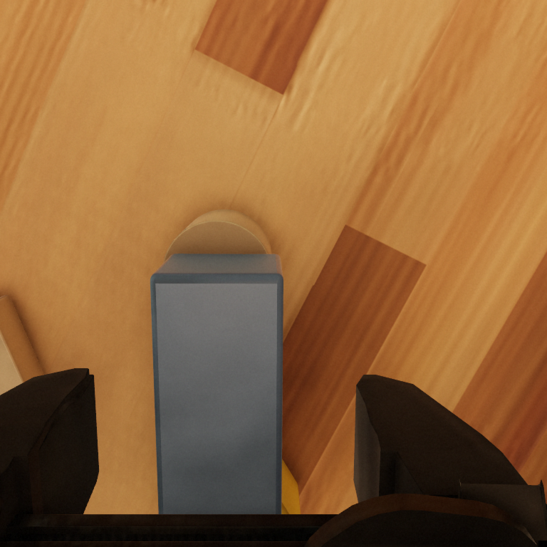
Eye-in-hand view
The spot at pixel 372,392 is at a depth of 11.2 cm.
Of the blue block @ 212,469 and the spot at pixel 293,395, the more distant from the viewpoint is the spot at pixel 293,395.
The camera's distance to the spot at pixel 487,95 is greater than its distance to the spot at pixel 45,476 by 8.1 cm.
